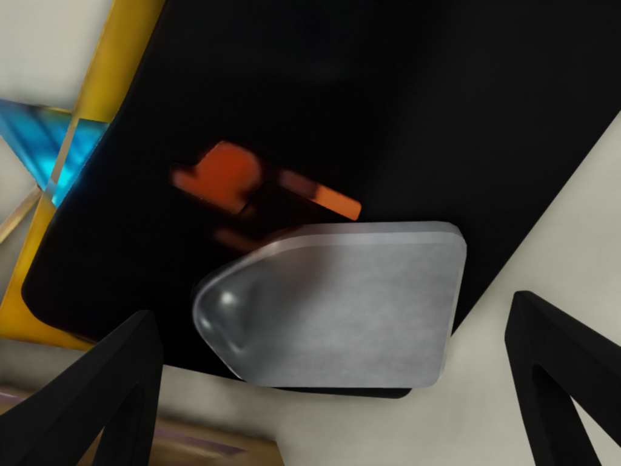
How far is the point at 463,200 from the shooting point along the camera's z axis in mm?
106

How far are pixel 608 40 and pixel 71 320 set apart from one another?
11.7cm

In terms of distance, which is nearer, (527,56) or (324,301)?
(527,56)

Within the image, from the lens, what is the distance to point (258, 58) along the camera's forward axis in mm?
88

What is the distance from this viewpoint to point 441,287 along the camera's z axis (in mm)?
111

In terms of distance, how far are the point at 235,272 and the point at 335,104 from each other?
0.122 ft

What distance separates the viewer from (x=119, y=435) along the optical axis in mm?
104

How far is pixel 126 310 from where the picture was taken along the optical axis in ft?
0.39

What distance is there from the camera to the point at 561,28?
8.7 cm

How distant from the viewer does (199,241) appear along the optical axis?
0.11 m

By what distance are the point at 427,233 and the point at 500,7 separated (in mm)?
40

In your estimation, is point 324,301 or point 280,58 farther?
point 324,301

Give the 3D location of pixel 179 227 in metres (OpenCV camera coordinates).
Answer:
(-0.026, -0.001, 0.107)

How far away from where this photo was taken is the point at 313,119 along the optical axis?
0.311ft

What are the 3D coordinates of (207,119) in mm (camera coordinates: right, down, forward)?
(-18, -19, 94)

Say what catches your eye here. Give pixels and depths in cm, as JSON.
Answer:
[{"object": "light brown wooden strip", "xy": [19, 216], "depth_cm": 11.7}]

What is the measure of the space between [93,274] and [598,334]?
95 mm
